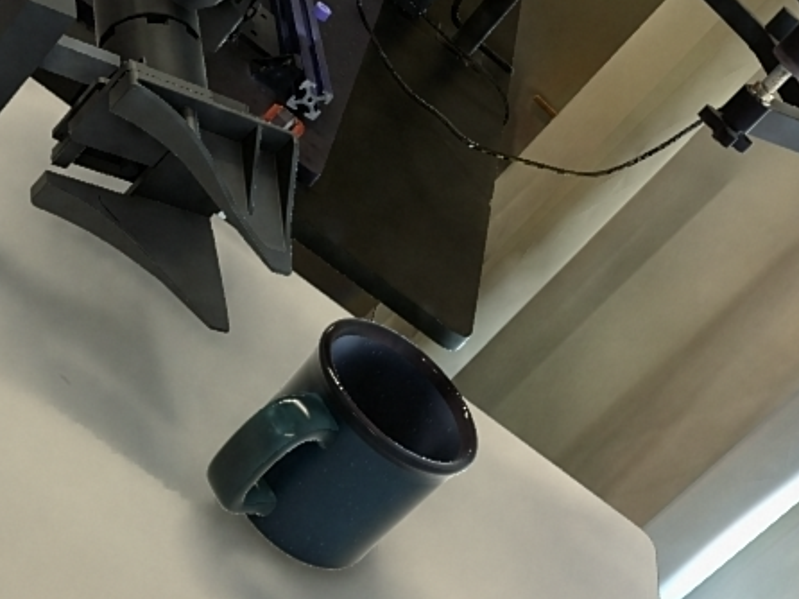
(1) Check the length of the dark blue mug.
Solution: I'd put the dark blue mug at 0.133 m.
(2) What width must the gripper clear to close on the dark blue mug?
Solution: Roughly 0.093 m.
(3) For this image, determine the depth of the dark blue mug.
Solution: I'd estimate 0.757 m.
